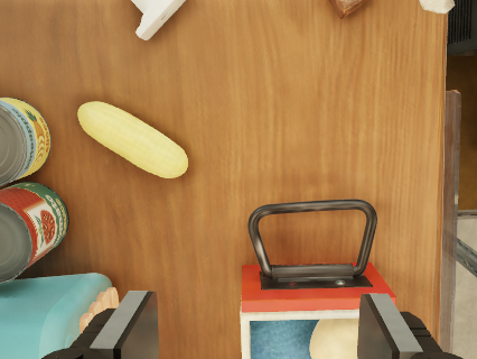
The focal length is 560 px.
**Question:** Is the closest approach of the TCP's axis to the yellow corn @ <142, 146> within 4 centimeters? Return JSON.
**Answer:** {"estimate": false}

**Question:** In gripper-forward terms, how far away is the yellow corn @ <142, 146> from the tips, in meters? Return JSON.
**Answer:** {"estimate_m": 0.29}

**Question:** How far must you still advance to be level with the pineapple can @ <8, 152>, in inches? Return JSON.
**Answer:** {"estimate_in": 11}

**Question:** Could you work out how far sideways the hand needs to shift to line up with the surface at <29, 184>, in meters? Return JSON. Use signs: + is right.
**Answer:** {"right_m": -0.19}

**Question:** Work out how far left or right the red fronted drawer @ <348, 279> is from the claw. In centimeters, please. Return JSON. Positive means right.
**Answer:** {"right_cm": 7}

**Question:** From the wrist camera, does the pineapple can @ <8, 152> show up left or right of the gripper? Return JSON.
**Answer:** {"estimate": "left"}

